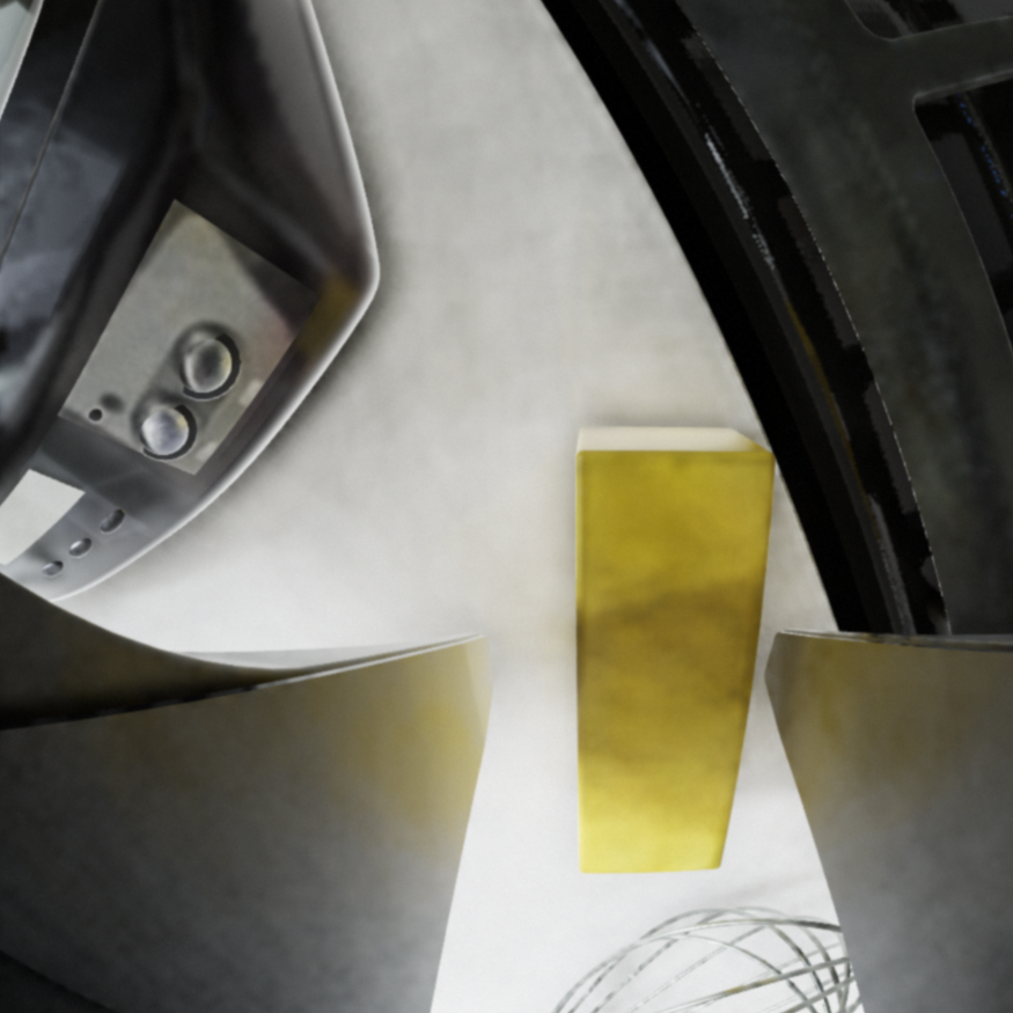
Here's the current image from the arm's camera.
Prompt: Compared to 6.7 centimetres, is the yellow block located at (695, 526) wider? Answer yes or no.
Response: no

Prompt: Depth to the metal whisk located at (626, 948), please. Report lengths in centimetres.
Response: 10.5 centimetres

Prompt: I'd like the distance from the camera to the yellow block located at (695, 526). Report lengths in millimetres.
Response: 81 millimetres

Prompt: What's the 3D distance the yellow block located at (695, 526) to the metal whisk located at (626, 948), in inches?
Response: 3.9 inches

